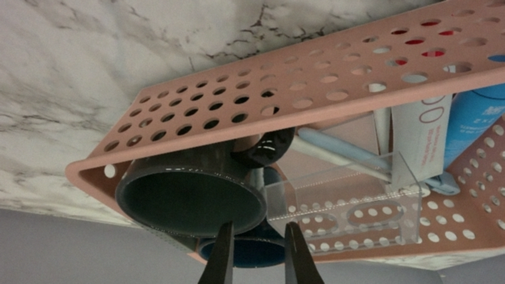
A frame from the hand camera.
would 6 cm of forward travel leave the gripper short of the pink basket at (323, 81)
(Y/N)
Y
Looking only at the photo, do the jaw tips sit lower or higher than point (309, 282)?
higher
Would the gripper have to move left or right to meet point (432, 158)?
right
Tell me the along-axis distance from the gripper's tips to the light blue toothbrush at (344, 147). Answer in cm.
9.5
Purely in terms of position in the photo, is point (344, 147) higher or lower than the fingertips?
higher
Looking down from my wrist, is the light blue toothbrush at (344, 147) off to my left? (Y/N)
N
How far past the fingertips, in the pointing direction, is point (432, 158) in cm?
7.4
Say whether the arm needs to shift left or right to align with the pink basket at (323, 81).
right
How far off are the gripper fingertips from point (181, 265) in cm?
34.9
